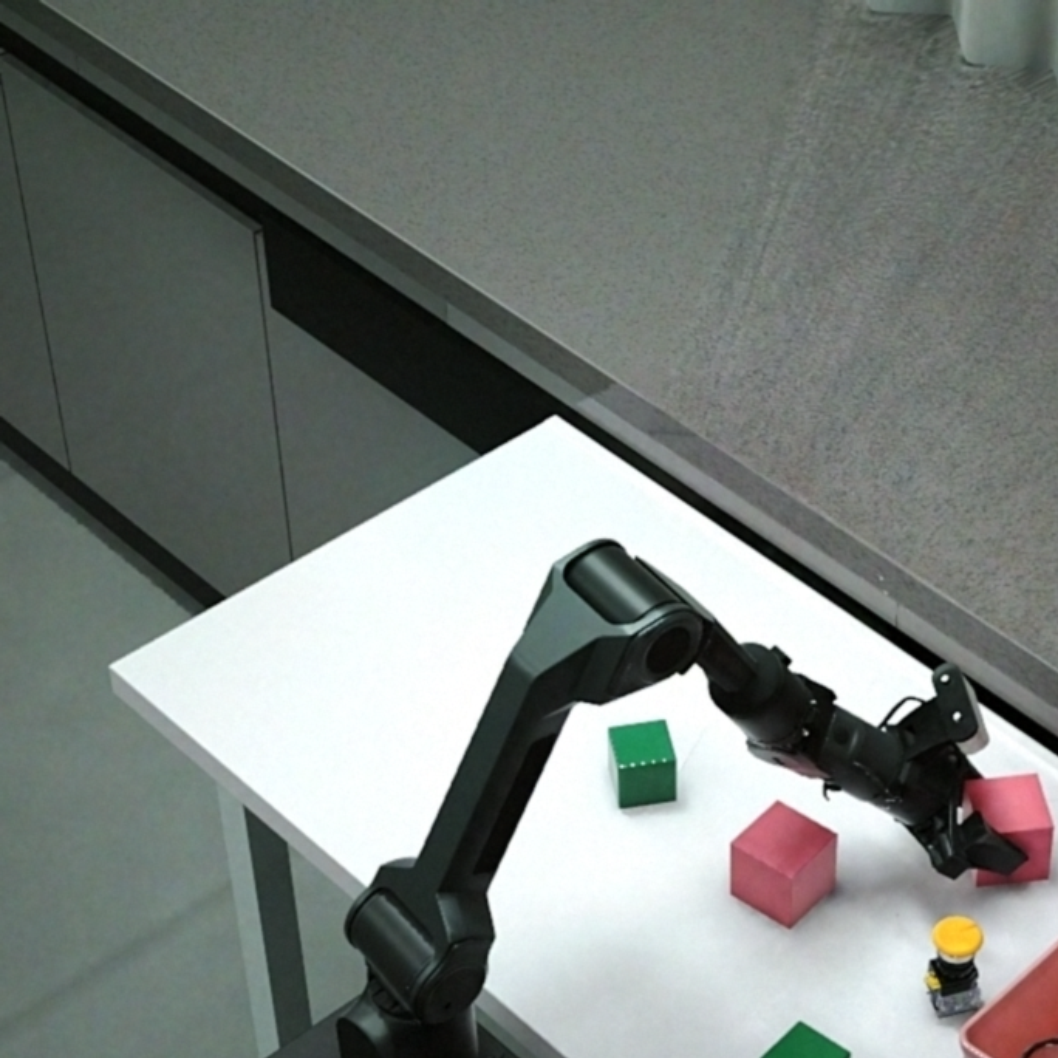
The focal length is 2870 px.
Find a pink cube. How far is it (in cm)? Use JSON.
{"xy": [780, 840], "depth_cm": 219.8}
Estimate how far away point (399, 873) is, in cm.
197.3
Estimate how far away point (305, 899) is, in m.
3.221
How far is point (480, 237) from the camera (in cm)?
273.0
